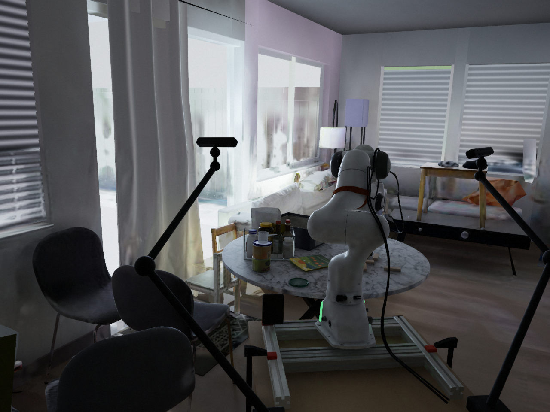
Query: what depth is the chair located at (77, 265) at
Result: about 2.41m
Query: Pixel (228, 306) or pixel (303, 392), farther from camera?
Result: pixel (228, 306)
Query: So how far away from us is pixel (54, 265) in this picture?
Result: about 2.29m
